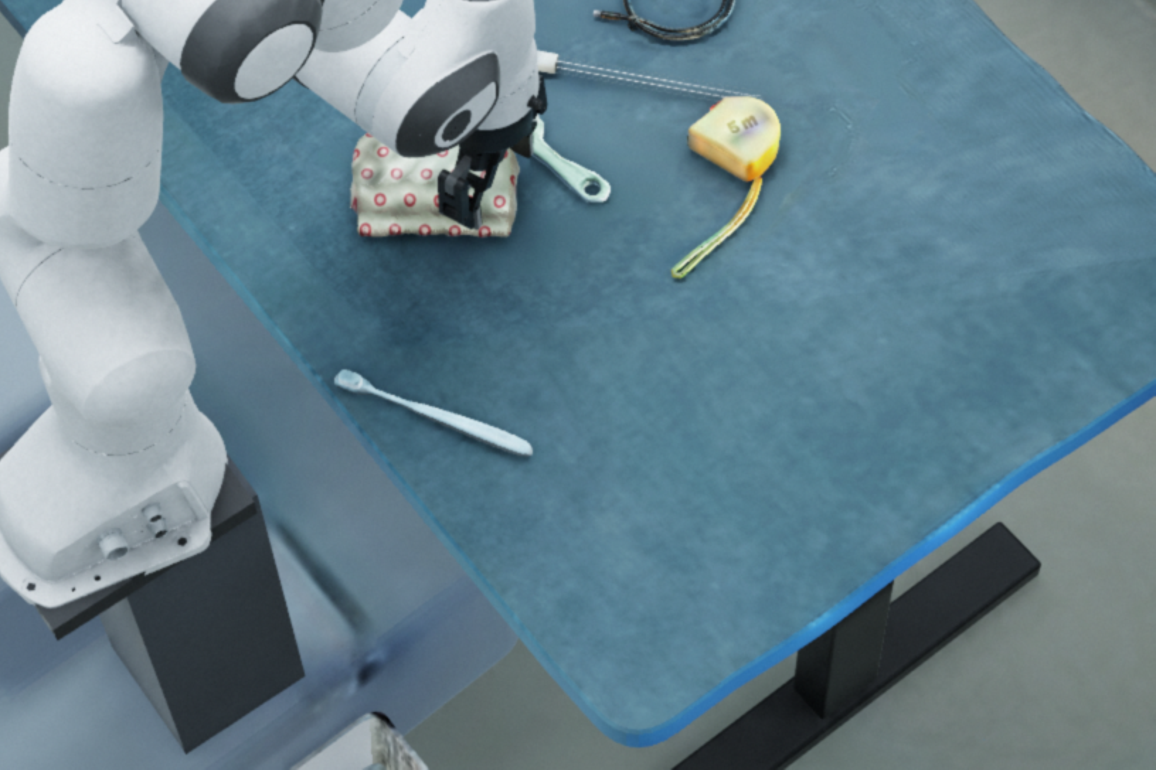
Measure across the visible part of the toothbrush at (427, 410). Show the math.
Physical span ≈ 18.7 cm
Endpoints: (336, 376), (532, 451)
Span in the image = sqrt((532 - 336)^2 + (451 - 376)^2) = 210 px
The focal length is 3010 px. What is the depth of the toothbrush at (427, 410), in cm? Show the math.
Distance = focal length * physical span / span in the image = 3010 * 18.7 / 210 = 268.0 cm
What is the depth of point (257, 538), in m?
2.67
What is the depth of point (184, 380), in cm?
226.6
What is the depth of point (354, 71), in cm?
241.9
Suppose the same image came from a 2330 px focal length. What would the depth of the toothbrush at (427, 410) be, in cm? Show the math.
Distance = focal length * physical span / span in the image = 2330 * 18.7 / 210 = 207.5 cm
